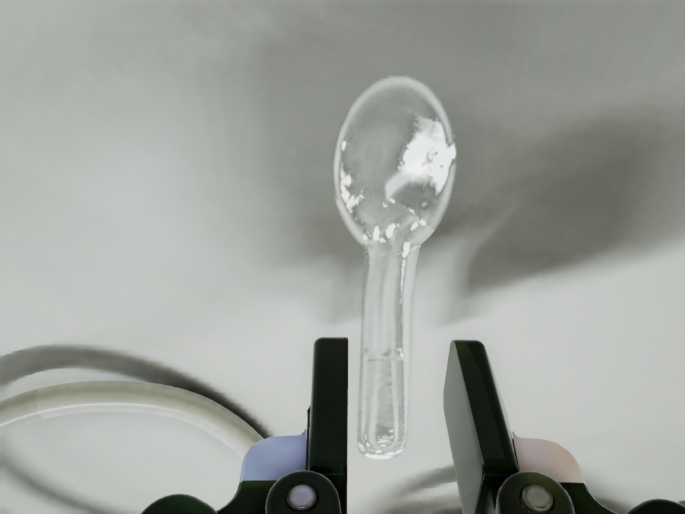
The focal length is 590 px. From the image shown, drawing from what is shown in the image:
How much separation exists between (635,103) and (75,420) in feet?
0.569

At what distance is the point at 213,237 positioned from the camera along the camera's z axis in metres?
0.143

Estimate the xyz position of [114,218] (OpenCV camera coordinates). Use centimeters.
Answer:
(-5.4, -0.9, 14.0)

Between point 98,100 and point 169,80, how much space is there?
0.016 m

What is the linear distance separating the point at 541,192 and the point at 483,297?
0.032m

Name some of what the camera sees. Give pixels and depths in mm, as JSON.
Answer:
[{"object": "coiled power cable", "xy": [237, 428], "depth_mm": 172}, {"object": "clear plastic spoon", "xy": [387, 185], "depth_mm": 134}]

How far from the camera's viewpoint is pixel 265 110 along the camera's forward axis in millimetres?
125

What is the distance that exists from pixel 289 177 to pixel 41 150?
0.055 m

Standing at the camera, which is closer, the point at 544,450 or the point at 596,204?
the point at 544,450

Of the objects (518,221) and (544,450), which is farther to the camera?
(518,221)

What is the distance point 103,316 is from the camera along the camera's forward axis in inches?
6.16

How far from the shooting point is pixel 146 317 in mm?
157

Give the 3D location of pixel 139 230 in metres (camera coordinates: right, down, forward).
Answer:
(-0.049, -0.006, 0.142)

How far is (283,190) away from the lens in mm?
136

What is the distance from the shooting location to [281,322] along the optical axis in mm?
158

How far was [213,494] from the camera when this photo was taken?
0.199 m

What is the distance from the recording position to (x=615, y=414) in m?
0.178

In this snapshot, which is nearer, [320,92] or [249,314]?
[320,92]
